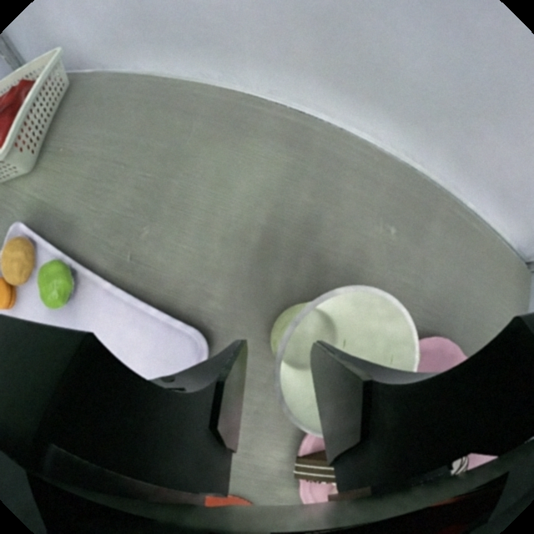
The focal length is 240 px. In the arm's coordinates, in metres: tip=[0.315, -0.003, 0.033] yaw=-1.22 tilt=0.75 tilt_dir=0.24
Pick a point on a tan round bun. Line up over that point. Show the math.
Tan round bun: pixel (12, 254)
Where the gripper would land: (262, 320)
Offset right in the picture ≈ -0.285 m
Offset up in the picture ≈ 0.055 m
Picture right, in the arm's axes = (cos(yaw), sin(yaw)) = (cos(-1.22), sin(-1.22)) = (0.344, -0.939)
Picture up, in the arm's axes = (-sin(yaw), cos(yaw)) = (0.939, 0.344)
Move = offset right × picture right + offset up × picture up = -0.285 × (0.344, -0.939) + 0.055 × (0.939, 0.344) = (-0.046, 0.287) m
New position = tip + move = (0.315, -0.003) + (-0.046, 0.287) = (0.269, 0.284) m
Distance to move = √((-0.046)² + 0.287²) = 0.291 m
Lined up to begin with (within 0.02 m)? 0.291 ≥ 0.02, so no
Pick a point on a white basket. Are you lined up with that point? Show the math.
White basket: pixel (25, 163)
Where the gripper would land: (262, 320)
Offset right in the picture ≈ -0.325 m
Offset up in the picture ≈ 0.185 m
Picture right, in the arm's axes = (cos(yaw), sin(yaw)) = (cos(-1.22), sin(-1.22)) = (0.344, -0.939)
Picture up, in the arm's axes = (-sin(yaw), cos(yaw)) = (0.939, 0.344)
Move = offset right × picture right + offset up × picture up = -0.325 × (0.344, -0.939) + 0.185 × (0.939, 0.344) = (0.062, 0.369) m
New position = tip + move = (0.315, -0.003) + (0.062, 0.369) = (0.377, 0.366) m
Distance to move = √(0.062² + 0.369²) = 0.374 m
Lined up (within 0.02 m)? 0.374 ≥ 0.02, so no
